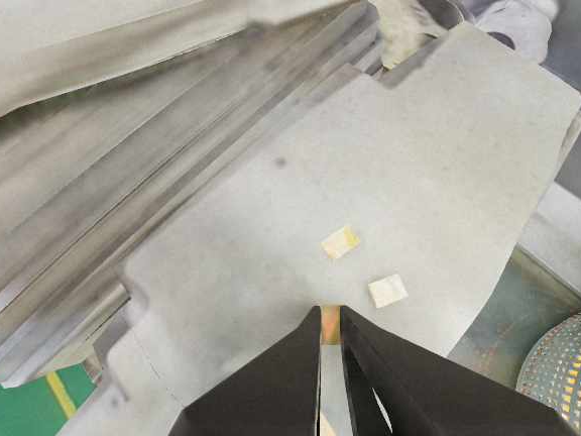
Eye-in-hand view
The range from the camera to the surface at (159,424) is 110 mm.
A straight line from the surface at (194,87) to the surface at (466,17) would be 376 mm long.
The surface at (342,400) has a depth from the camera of 105 mm.
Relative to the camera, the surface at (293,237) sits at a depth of 131 mm.
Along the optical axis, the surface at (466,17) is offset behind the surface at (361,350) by 229 mm.
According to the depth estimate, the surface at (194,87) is 150 mm from the camera.
